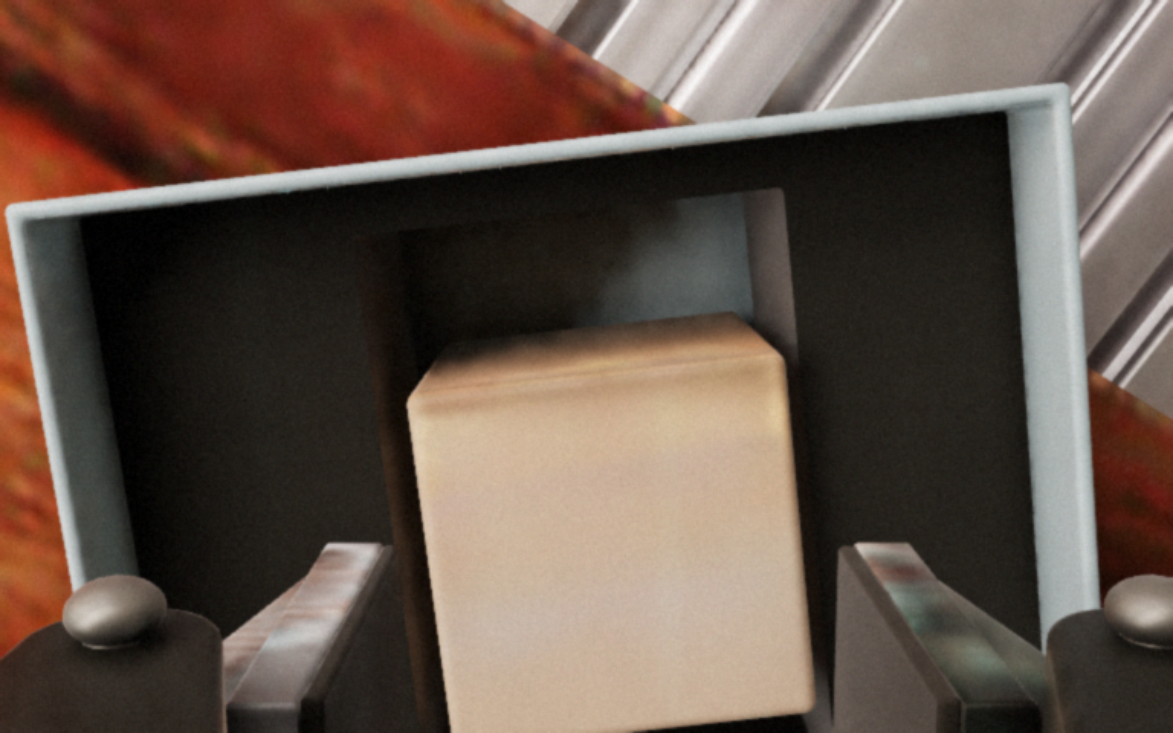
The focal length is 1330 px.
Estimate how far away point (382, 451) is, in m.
0.206
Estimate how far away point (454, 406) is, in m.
0.196
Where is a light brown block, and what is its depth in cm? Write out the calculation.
Pixel: (640, 510)
Opposite edges: (426, 549), (798, 508)
Size in pixels = sqrt((798 - 426)**2 + (549 - 508)**2) = 374 px
Real size ~ 5.6 cm
Distance = focal length * real size / size in pixels = 1330 * 5.6 / 374 = 19.9 cm
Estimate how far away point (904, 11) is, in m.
0.249
